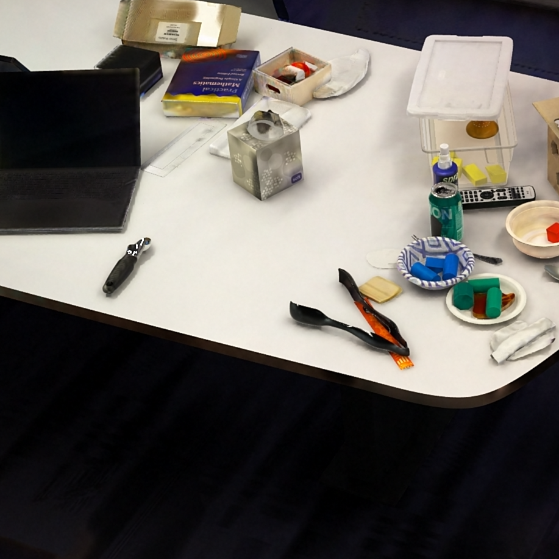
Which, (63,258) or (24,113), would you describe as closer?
(63,258)

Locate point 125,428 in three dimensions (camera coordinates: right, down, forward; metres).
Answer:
(-0.384, 0.374, 4.034)

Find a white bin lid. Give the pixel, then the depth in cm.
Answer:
(480, 65), 357.2 cm

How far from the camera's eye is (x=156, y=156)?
11.885 feet

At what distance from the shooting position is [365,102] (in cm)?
372.3

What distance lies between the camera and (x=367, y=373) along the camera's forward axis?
2.985 meters

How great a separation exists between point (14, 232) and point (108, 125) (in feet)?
1.099

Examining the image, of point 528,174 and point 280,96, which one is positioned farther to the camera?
point 280,96

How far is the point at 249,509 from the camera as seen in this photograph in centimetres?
377.7

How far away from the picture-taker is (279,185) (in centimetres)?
346.0

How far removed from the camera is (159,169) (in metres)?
3.581

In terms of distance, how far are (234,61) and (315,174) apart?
0.473 meters

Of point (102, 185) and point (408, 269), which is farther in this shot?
point (102, 185)

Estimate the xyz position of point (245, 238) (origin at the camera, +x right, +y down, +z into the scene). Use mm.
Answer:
(-70, -85, 3351)

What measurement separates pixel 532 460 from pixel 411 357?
36.41 inches

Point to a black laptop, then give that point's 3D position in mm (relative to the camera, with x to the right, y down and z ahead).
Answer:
(91, 179), at (-415, -220, 3551)

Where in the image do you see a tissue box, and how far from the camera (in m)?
(264, 171), 3.413 m

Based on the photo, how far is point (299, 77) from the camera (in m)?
3.734

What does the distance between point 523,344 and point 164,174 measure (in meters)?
0.972

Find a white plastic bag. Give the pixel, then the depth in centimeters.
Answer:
[354,66], 381.3 centimeters

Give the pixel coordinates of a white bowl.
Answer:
(537,216)

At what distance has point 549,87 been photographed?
370.1 centimetres
